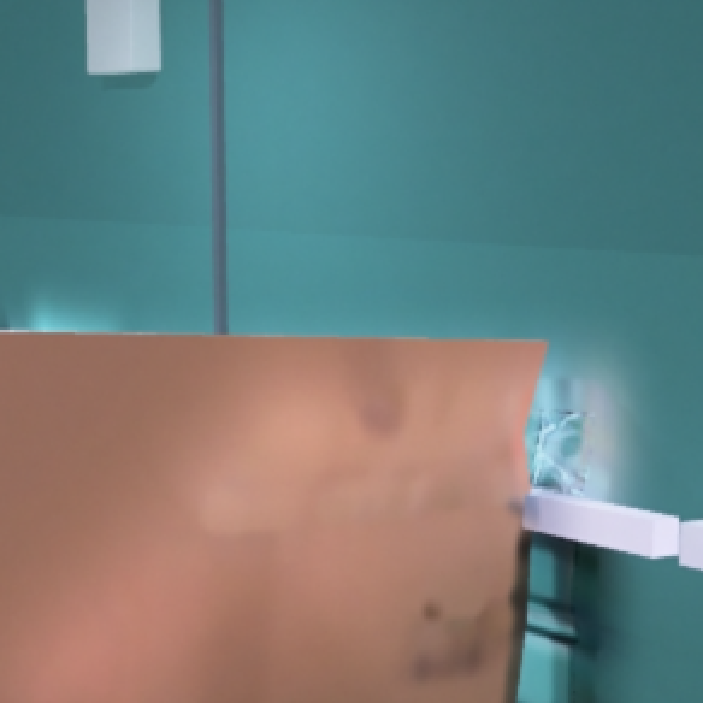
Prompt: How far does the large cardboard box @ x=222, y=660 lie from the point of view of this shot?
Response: 4.2 feet.

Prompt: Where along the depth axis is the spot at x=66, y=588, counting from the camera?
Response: 4.0 feet.

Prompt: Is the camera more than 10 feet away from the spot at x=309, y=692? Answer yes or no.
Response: No.

